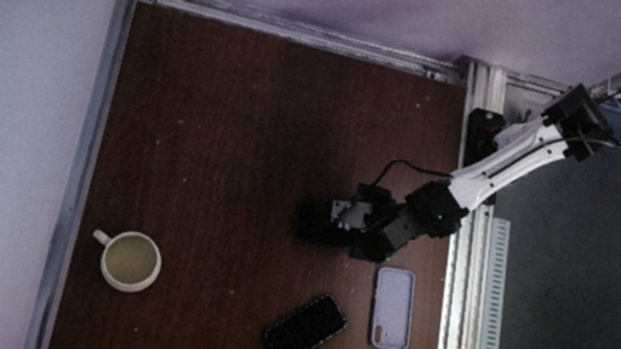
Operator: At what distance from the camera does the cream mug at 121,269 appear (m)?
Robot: 1.18
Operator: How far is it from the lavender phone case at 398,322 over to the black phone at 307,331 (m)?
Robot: 0.18
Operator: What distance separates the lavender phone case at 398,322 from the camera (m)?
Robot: 1.29
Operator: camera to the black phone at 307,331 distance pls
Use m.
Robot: 1.23
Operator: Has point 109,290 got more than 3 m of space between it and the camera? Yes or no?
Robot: No
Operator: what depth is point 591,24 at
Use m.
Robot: 1.24
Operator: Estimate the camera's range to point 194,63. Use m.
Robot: 1.29
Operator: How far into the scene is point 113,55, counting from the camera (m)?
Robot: 1.27
